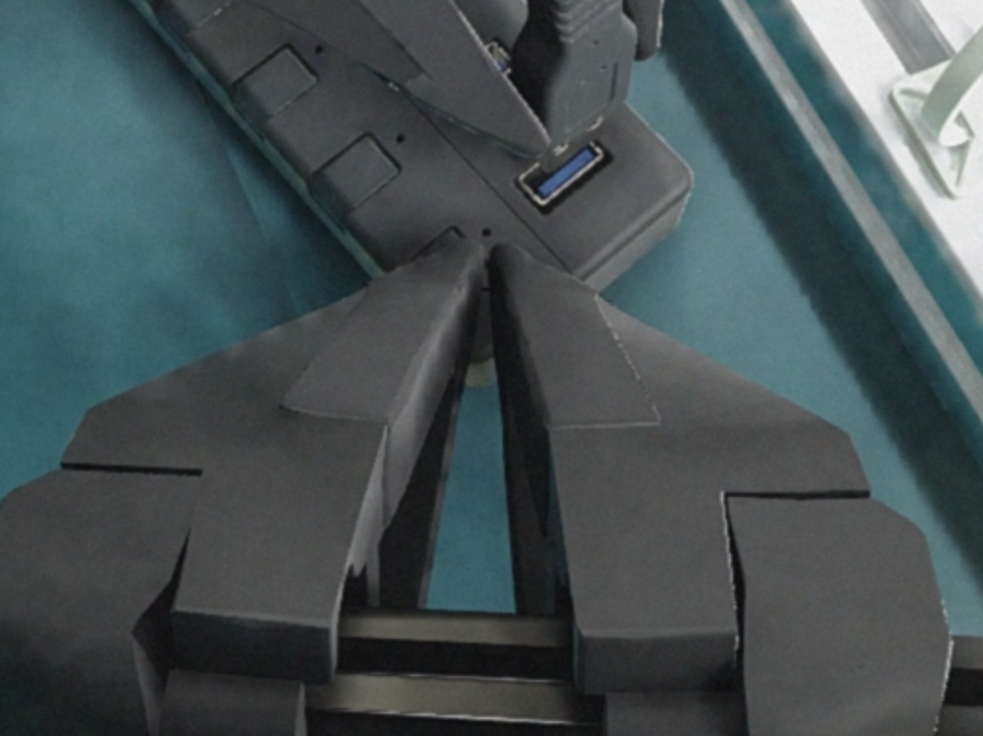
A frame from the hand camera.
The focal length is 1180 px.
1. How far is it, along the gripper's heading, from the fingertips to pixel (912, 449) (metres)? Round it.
around 0.01 m
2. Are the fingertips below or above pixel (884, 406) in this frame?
above
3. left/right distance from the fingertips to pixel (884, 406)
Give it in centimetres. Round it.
7 cm to the right
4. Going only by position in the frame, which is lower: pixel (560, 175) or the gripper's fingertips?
the gripper's fingertips
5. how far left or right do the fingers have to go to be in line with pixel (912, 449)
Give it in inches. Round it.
3 in to the right
